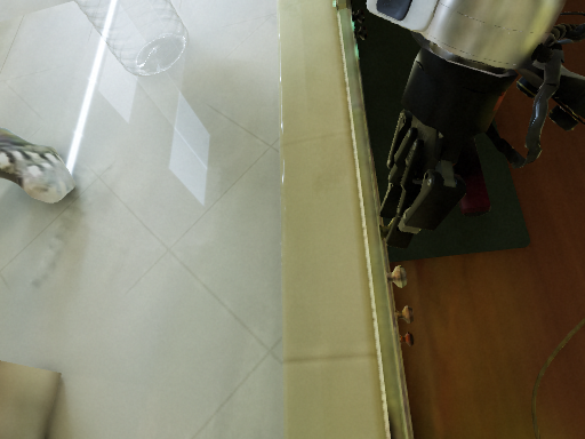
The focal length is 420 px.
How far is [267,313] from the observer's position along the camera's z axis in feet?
0.882

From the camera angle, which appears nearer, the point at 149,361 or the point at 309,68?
the point at 149,361

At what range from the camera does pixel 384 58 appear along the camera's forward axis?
5.113 ft

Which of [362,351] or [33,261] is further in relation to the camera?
[33,261]

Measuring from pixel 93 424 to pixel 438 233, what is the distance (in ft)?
3.588

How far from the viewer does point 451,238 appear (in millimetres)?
1196

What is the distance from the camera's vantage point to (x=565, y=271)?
3.562ft

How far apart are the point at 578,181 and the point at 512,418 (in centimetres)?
66.8

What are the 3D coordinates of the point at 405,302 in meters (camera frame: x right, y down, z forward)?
(0.306, 0.225, 1.153)

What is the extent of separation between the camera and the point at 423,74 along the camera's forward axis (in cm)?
32.0

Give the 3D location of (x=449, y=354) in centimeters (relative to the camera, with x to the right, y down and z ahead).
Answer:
(39.6, 34.1, 106.7)

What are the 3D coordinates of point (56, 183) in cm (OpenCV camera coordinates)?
(-19.1, -2.9, 34.2)

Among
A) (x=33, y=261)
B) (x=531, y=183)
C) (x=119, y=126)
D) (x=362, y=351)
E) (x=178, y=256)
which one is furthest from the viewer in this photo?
(x=531, y=183)

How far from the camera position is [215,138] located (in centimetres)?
34.7

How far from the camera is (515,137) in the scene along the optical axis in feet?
4.223

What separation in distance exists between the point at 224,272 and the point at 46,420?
14.6 centimetres

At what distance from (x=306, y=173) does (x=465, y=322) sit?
952 millimetres

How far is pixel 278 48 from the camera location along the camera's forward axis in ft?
1.208

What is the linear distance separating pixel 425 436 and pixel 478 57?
97.0 centimetres

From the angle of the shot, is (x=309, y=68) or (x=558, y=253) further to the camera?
(x=558, y=253)

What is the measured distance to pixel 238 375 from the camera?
256 millimetres

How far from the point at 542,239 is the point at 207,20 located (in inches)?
42.04

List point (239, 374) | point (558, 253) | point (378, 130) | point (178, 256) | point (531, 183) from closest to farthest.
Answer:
point (239, 374), point (178, 256), point (558, 253), point (531, 183), point (378, 130)
